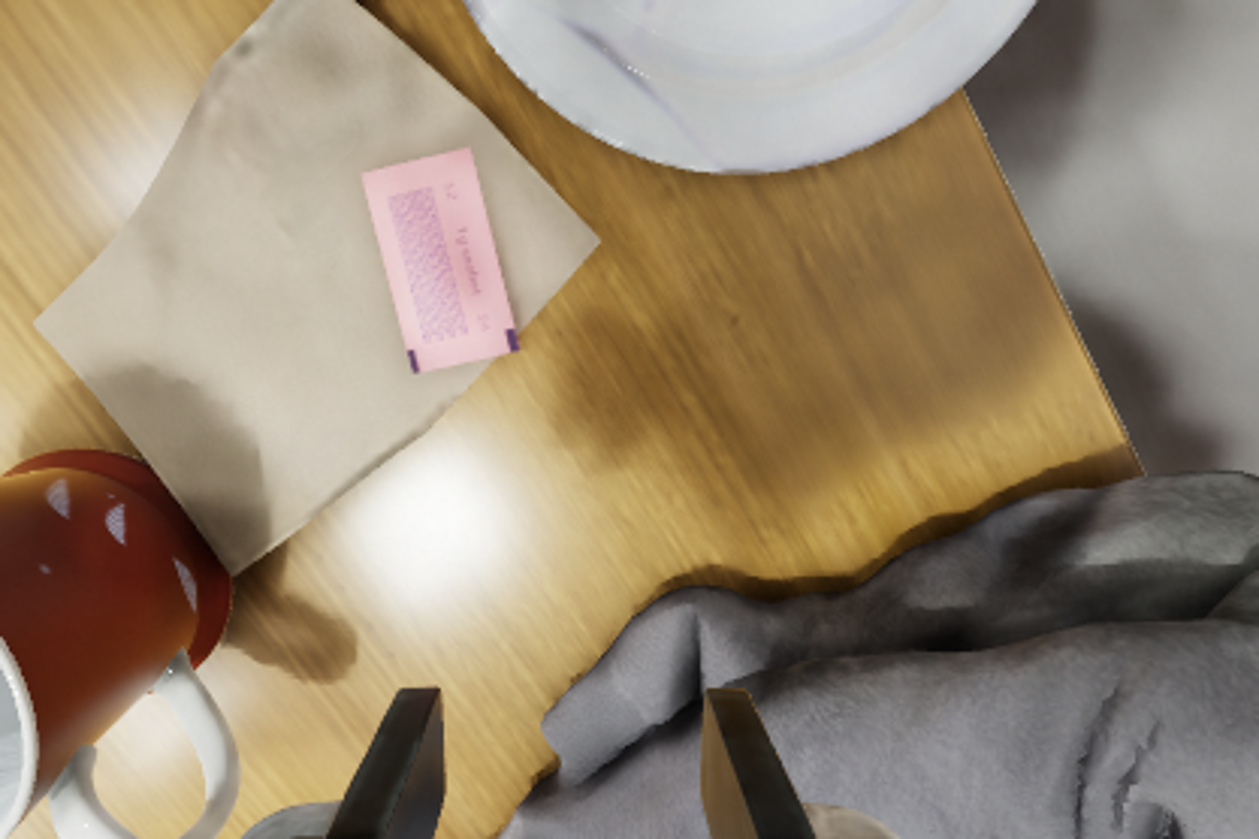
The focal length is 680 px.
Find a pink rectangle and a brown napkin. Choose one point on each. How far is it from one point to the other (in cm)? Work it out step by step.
Pink rectangle: at (424, 194), depth ≈ 20.5 cm
Brown napkin: at (276, 245), depth ≈ 21.0 cm
Gap in the image plane ≈ 4.8 cm
Depth gap = 21.0 - 20.5 = 0.5 cm
Distance = sqrt(gap in the image plane^2 + depth gap^2) = sqrt(4.8^2 + 0.5^2) = 4.8 cm
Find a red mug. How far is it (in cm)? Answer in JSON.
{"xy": [107, 599], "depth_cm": 18.2}
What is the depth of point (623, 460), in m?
0.23
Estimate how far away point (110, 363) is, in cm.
22.2
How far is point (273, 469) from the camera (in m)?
0.22
